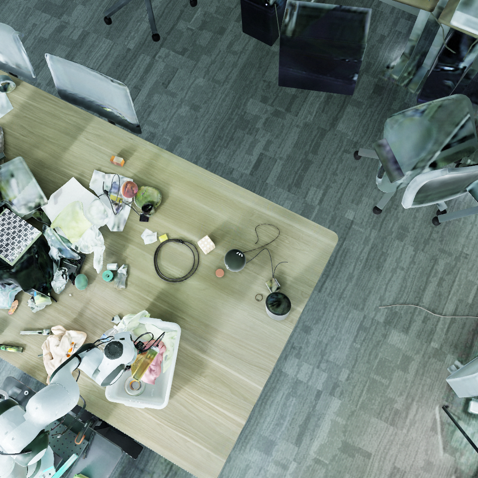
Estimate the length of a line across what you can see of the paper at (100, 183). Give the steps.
Real size ≈ 11.2 cm
Opposite edges: (97, 194), (104, 173)
Size in pixels = √((104 − 97)² + (194 − 173)²) = 22 px
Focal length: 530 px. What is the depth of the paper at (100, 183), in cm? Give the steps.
Depth = focal length × real size / size in pixels = 530 × 11.2 / 22 = 269.8 cm
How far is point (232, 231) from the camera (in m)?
2.509
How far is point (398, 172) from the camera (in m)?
2.492
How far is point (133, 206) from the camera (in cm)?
256.8
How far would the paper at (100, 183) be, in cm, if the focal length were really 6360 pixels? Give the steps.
Depth = focal length × real size / size in pixels = 6360 × 11.2 / 22 = 3237.8 cm
